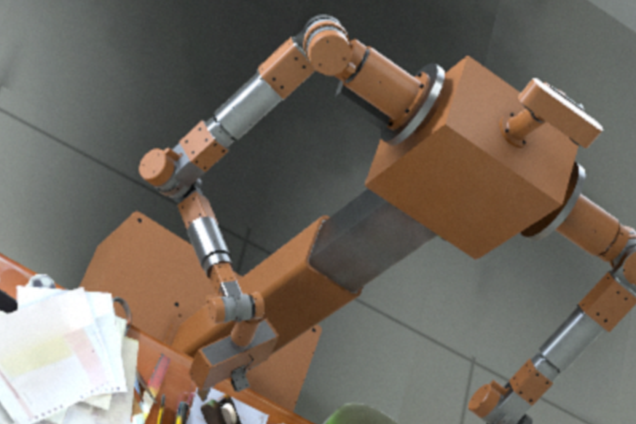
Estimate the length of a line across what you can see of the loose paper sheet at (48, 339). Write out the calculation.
Physical span ≈ 23.9 cm
Edges: (17, 296), (98, 407)
Span in pixels = sqrt((98 - 17)^2 + (407 - 296)^2) = 137 px
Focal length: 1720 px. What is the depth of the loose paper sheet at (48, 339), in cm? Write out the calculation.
Depth = focal length * physical span / span in pixels = 1720 * 23.9 / 137 = 300.1 cm
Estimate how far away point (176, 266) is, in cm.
411.3
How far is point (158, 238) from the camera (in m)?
4.117
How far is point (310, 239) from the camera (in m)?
3.526
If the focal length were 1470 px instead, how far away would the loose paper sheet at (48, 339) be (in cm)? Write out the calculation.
Depth = focal length * physical span / span in pixels = 1470 * 23.9 / 137 = 256.4 cm
